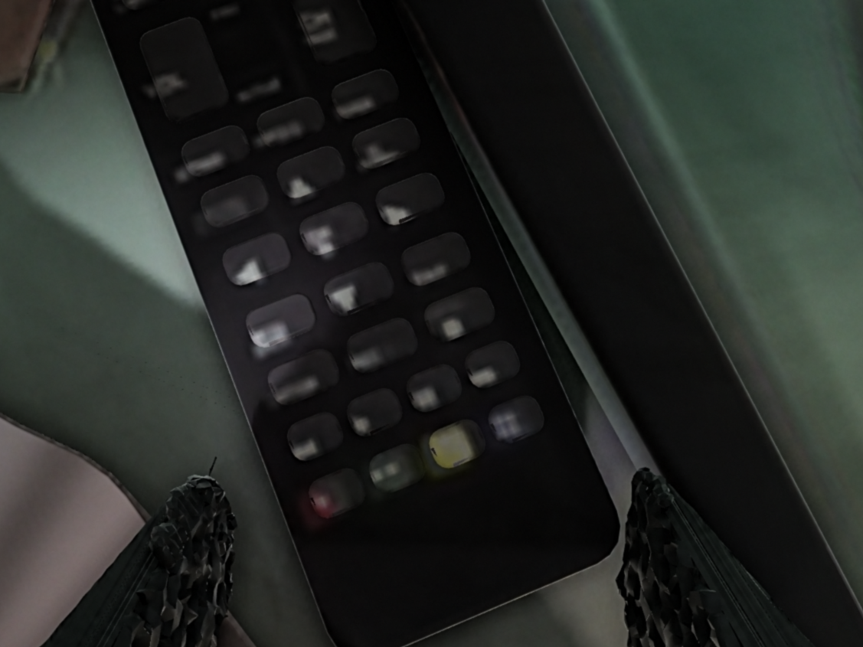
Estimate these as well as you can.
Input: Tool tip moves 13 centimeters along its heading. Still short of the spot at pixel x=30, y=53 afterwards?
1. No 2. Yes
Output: 1.
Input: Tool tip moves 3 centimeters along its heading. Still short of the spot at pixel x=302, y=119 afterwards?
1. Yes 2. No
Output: 1.
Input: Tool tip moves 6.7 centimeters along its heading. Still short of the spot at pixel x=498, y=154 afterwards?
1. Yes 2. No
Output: 2.
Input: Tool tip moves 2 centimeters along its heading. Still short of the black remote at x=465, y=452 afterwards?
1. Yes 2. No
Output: 2.
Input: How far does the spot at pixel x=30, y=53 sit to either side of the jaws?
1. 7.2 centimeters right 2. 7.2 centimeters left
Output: 2.
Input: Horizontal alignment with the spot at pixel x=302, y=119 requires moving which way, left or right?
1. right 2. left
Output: 2.
